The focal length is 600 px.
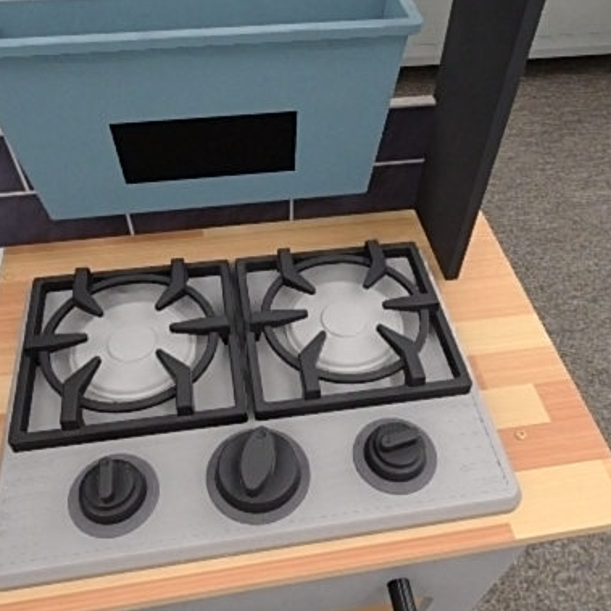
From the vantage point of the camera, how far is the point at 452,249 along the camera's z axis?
43.6 cm

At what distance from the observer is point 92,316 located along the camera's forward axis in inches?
16.08

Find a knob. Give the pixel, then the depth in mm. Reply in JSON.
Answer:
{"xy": [107, 500], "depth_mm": 301}

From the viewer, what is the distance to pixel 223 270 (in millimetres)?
427

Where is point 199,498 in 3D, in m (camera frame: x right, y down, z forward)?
(-0.058, 0.107, 0.322)

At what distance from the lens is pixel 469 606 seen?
1.475 feet

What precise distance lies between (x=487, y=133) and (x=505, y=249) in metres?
0.960

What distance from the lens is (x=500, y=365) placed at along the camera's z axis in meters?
0.404

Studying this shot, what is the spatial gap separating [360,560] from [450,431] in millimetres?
94

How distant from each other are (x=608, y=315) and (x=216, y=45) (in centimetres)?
104.5

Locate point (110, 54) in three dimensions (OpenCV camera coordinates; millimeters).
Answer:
(-104, -133, 329)

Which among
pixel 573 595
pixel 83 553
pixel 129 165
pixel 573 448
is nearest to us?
pixel 83 553

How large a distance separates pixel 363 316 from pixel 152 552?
19.6 cm

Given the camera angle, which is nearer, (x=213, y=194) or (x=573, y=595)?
(x=213, y=194)

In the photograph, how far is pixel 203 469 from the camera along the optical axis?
0.334 m

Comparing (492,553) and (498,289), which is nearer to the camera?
(492,553)

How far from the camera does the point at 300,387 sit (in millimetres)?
373

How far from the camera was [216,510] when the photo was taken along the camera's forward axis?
1.043 ft
